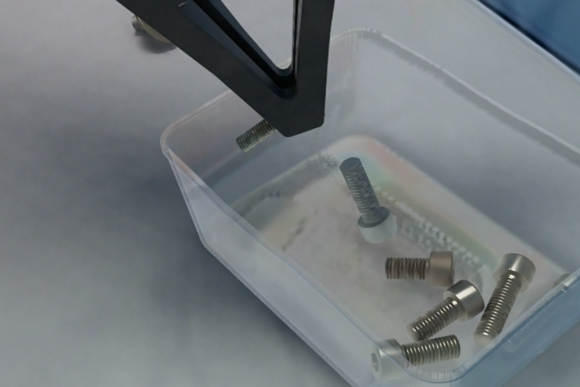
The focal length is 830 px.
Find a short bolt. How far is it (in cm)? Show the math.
Location: (460, 294)
Edge pixels: (408, 337), (478, 291)
Size in the image = √((478 - 408)² + (337 - 291)²) = 84 px
True size ≈ 2.8 cm
Depth = focal length · true size / size in the image = 830 · 2.8 / 84 = 27.7 cm
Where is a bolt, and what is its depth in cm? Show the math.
Location: (432, 266)
Edge pixels: (384, 269), (454, 269)
Size in the image = 454 - 384 = 70 px
True size ≈ 2.5 cm
Depth = focal length · true size / size in the image = 830 · 2.5 / 70 = 29.6 cm
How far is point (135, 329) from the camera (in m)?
0.297
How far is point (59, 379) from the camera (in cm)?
28.4
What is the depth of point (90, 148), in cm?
36.4
